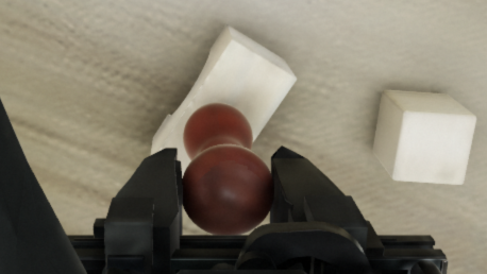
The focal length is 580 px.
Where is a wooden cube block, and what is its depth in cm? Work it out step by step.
Location: (440, 137)
Edge pixels: (375, 134), (471, 140)
Size in pixels = √((471 − 375)² + (140 − 134)²) = 96 px
Actual size ≈ 3.9 cm
Distance = focal length × actual size / size in pixels = 580 × 3.9 / 96 = 23.6 cm
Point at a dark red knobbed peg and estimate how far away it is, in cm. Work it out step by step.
Location: (231, 183)
Edge pixels: (186, 168), (268, 168)
Size in pixels = 268 − 186 = 82 px
Actual size ≈ 2.4 cm
Distance = focal length × actual size / size in pixels = 580 × 2.4 / 82 = 17.0 cm
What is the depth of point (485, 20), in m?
0.244
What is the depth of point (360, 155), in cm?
25.8
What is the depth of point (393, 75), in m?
0.249
